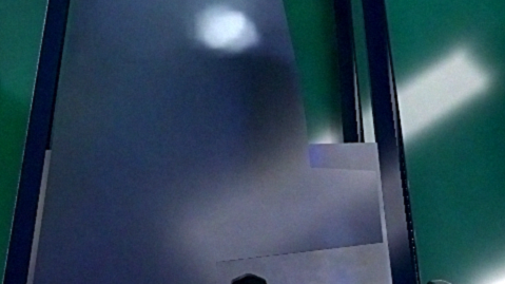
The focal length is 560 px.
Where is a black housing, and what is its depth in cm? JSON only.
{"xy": [135, 214], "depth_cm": 9.8}
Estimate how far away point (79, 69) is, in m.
0.111
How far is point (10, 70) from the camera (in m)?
0.157
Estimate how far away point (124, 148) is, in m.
0.104
